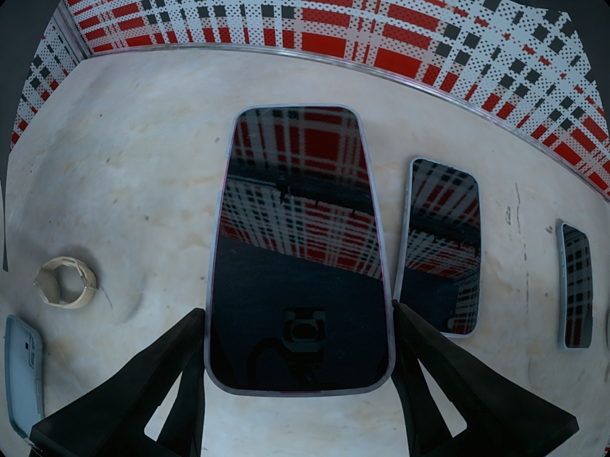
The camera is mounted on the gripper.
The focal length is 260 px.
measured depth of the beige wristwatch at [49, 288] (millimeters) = 148
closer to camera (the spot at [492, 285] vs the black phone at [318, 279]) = black phone at [318, 279]
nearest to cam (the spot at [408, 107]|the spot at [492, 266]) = spot at [492, 266]
